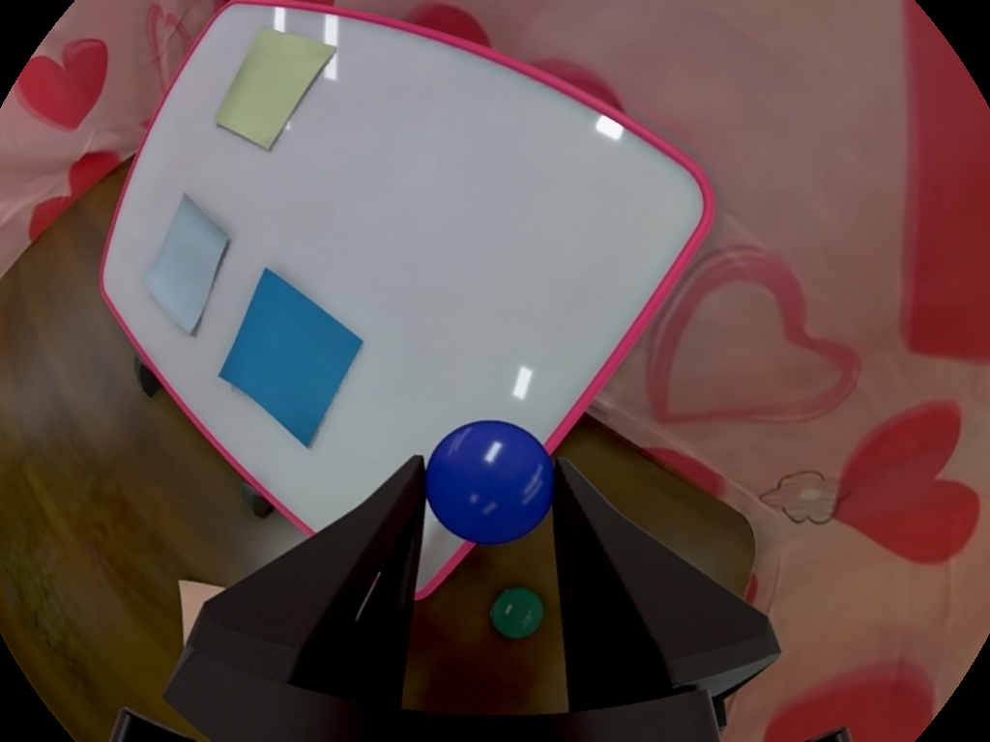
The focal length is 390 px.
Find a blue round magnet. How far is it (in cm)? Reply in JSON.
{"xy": [501, 463], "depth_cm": 10.6}
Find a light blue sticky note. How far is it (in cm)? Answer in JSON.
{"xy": [188, 271], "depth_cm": 19.7}
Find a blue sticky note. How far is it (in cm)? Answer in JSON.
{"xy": [270, 328], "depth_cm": 19.3}
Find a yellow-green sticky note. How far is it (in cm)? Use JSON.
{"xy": [264, 116], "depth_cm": 17.3}
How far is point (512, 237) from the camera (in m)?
0.166
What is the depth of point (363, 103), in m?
0.165
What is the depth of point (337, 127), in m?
0.170
